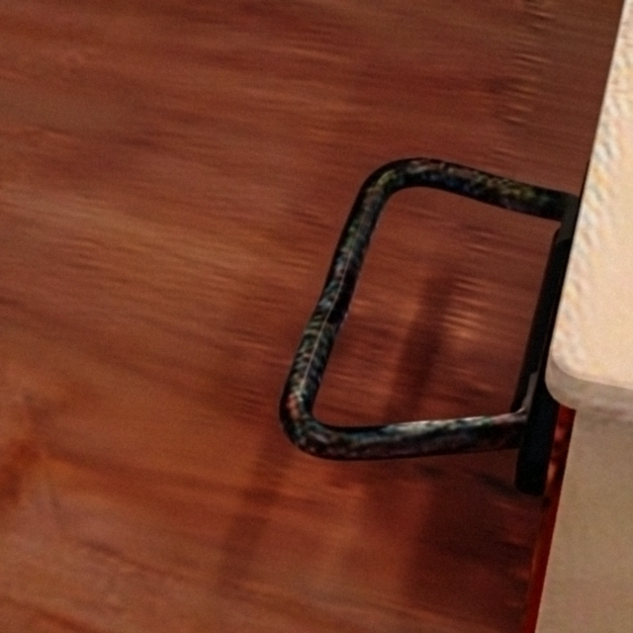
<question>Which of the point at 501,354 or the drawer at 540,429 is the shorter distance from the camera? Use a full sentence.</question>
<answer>Comparing how far the point at 501,354 and the drawer at 540,429 are from the camera, the nearer is the drawer at 540,429.</answer>
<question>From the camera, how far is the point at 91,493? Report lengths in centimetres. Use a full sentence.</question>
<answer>The distance from the camera to the point at 91,493 comes out to 38.4 centimeters.</answer>
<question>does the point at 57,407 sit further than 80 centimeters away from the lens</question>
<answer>no</answer>
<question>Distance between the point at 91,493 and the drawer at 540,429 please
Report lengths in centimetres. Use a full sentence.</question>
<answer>A string stretched from the point at 91,493 to the drawer at 540,429 would measure 11.7 centimeters.</answer>
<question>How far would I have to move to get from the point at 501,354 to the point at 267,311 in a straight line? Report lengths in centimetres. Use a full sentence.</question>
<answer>Measured in 3D, the distance from the point at 501,354 to the point at 267,311 is 6.5 centimeters.</answer>
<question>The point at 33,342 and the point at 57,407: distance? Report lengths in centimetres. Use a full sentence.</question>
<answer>The point at 33,342 and the point at 57,407 sit about 2.5 centimeters from each other.</answer>
